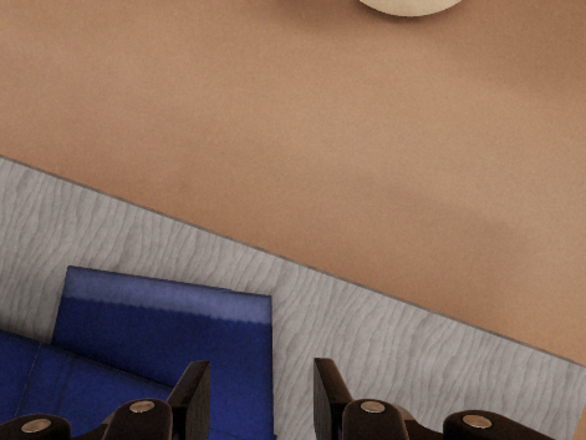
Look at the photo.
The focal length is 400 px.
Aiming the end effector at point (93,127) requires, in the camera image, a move up.
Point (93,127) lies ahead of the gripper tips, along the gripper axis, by 15.3 cm.
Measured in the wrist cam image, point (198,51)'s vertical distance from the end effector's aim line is 17.6 cm up.
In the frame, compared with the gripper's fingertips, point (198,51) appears higher.
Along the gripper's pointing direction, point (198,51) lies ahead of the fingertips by 15.1 cm.
